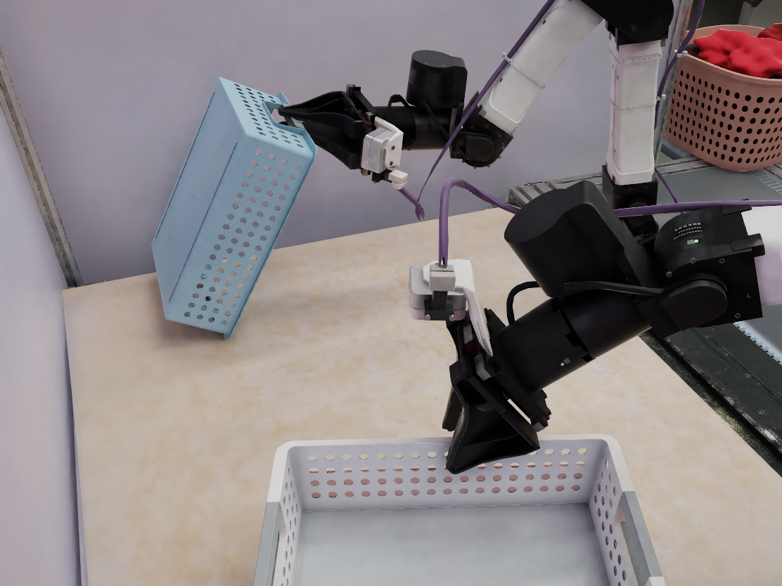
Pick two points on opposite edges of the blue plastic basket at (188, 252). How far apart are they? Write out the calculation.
True size ≈ 31.5 cm
Opposite edges: (184, 323), (275, 97)
Size in the image = √((275 - 184)² + (323 - 97)²) = 244 px
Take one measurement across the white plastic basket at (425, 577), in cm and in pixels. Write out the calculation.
True size ≈ 29.3 cm
Opposite edges: (259, 544), (652, 544)
Size in the image = 652 - 259 = 393 px
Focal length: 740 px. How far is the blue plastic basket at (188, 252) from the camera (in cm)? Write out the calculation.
Depth = focal length × true size / size in the image = 740 × 31.5 / 244 = 95.5 cm
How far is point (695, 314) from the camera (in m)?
0.500
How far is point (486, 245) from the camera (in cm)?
118.8
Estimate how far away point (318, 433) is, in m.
0.855
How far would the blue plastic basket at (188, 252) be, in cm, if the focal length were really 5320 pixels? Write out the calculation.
Depth = focal length × true size / size in the image = 5320 × 31.5 / 244 = 686.8 cm
